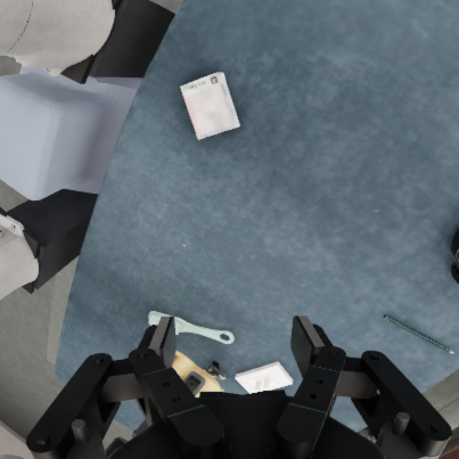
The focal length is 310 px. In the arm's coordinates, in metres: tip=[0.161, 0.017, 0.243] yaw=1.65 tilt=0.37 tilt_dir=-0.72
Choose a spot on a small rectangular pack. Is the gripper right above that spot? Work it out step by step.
Small rectangular pack: pixel (208, 90)
Spot straight below the gripper: (281, 191)
Error right in the image ≈ -0.091 m
Error up in the image ≈ 0.129 m
Image right, in the arm's axes = (cos(yaw), sin(yaw)) = (cos(1.65), sin(1.65)) = (-0.079, 0.997)
Image up, in the arm's axes = (-sin(yaw), cos(yaw)) = (-0.997, -0.079)
Move = error right × image right + error up × image up = -0.091 × (-0.079, 0.997) + 0.129 × (-0.997, -0.079) = (-0.121, -0.101) m
Target = tip + move = (0.161, 0.017) + (-0.121, -0.101) = (0.040, -0.084) m
Distance to move = √((-0.121)² + (-0.101)²) = 0.158 m
Lined up (within 0.02 m)? 0.158 ≥ 0.02, so no
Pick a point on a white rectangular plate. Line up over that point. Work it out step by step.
White rectangular plate: pixel (273, 376)
Spot straight below the gripper: (281, 191)
Error right in the image ≈ 0.027 m, ignoring height (the point only appears left of the landing spot because of the viewpoint)
Error up in the image ≈ -0.346 m
Image right, in the arm's axes = (cos(yaw), sin(yaw)) = (cos(1.65), sin(1.65)) = (-0.079, 0.997)
Image up, in the arm's axes = (-sin(yaw), cos(yaw)) = (-0.997, -0.079)
Move = error right × image right + error up × image up = 0.027 × (-0.079, 0.997) + (-0.346) × (-0.997, -0.079) = (0.343, 0.054) m
Target = tip + move = (0.161, 0.017) + (0.343, 0.054) = (0.504, 0.071) m
Distance to move = √(0.343² + 0.054²) = 0.347 m
Already lined up (within 0.02 m)? 0.347 ≥ 0.02, so no
